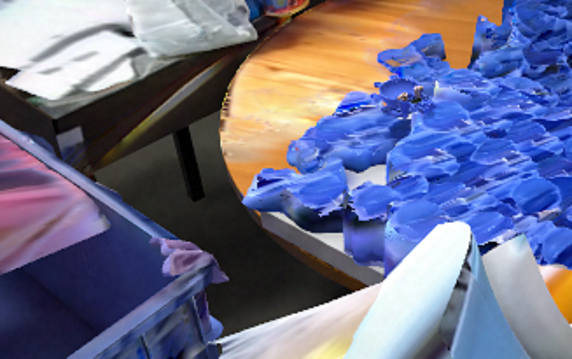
Q1. Who's closer to the camera, the spot at pixel (x=506, y=307) or the tray located at (x=326, y=251)? Format: JSON
A1. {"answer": "spot at pixel (x=506, y=307)"}

Q2. Tell me if the spot at pixel (x=350, y=114) is beyond 0.71m from the camera. Format: JSON
A2. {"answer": true}

Q3. Please report the distance between the lens and the spot at pixel (x=153, y=286). (in metres) Format: JSON
A3. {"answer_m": 1.2}

Q4. how far away is the spot at pixel (x=84, y=205) from the camera in this shot
(in metres) Format: JSON
A4. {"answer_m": 1.2}

Q5. Say the depth of the spot at pixel (x=98, y=188). (in metres) Format: JSON
A5. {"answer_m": 1.2}

